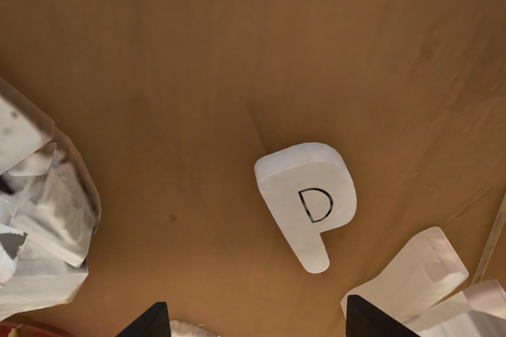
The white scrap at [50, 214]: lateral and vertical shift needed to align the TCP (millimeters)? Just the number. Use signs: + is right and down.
[-57, -28]
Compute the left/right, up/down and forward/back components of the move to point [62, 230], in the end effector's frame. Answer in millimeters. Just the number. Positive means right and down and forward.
[-56, -22, 10]
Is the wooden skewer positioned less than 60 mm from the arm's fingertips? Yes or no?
no
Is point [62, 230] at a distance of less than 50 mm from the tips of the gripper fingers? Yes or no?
no
